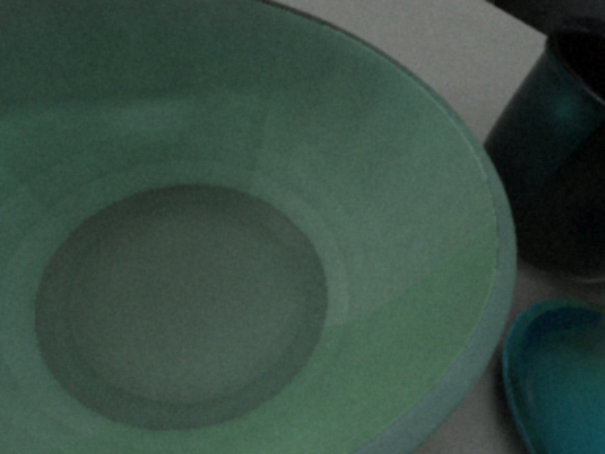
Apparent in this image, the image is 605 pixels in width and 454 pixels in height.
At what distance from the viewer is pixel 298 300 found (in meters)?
0.143

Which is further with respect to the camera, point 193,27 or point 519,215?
point 519,215

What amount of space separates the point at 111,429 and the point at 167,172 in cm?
10.6

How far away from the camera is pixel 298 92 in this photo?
0.486ft

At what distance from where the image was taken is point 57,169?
13.5cm

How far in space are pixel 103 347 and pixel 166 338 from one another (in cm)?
2.0

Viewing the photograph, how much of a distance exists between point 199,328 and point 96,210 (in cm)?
6.7

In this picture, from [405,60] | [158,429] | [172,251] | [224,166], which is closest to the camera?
[158,429]

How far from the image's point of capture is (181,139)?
0.161 meters

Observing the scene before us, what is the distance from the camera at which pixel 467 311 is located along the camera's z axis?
66mm

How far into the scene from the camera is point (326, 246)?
6.05 inches

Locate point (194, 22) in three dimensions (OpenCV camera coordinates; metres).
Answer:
(-0.041, -0.077, 0.138)

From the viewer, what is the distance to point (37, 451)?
0.073 m

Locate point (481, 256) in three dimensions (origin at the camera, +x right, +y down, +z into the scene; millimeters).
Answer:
(40, 7, 77)

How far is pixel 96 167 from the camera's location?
0.480 feet

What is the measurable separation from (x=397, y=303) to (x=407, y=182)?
0.044 m

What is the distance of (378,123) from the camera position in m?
0.132

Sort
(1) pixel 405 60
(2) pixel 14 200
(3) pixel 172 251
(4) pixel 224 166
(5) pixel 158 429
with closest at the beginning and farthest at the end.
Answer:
(5) pixel 158 429 < (2) pixel 14 200 < (3) pixel 172 251 < (4) pixel 224 166 < (1) pixel 405 60

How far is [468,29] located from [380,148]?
16.20 inches

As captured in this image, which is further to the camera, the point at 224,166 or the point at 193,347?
the point at 224,166

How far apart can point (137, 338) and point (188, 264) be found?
1.36 inches

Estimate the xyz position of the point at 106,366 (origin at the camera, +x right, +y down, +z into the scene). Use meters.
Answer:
(-0.064, 0.046, 0.114)

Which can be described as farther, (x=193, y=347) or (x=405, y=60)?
(x=405, y=60)
